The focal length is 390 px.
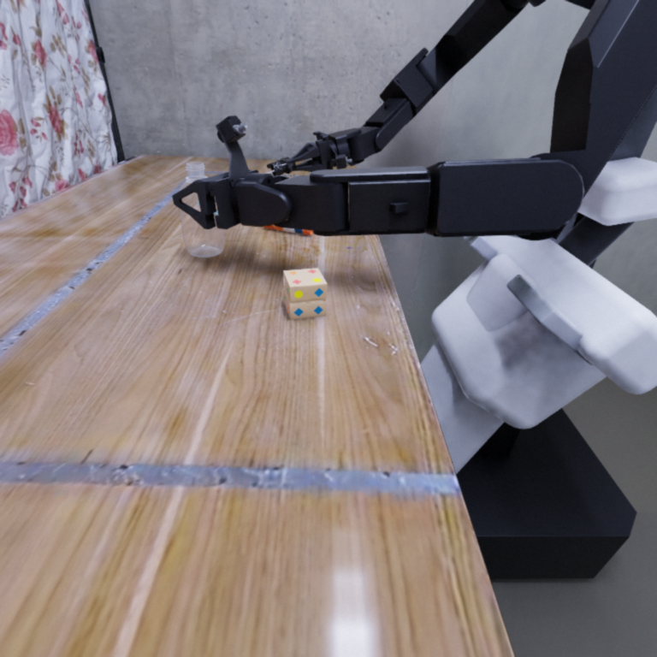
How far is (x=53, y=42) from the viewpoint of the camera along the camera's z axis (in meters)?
0.928

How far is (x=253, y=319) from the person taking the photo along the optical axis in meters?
0.502

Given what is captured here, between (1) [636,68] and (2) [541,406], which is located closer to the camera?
(1) [636,68]

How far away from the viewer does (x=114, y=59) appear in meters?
1.211

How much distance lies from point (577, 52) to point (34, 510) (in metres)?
0.698

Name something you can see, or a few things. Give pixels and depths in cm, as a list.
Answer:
- cube [304, 291]: 48.6 cm

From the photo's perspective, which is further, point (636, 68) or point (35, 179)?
point (35, 179)

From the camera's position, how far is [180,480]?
305 millimetres

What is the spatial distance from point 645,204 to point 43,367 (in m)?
0.864

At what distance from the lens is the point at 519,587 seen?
1.057 m

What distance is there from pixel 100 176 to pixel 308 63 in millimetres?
705

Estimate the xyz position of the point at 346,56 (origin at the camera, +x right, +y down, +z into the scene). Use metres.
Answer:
(0.056, -0.833, 1.208)

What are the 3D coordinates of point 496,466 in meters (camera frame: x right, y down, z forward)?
(0.467, 0.384, 1.093)

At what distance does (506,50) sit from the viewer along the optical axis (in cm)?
119.8

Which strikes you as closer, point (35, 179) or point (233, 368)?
point (233, 368)

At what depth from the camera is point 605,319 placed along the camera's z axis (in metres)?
0.580

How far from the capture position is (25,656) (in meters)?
0.212

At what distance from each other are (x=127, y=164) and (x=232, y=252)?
786mm
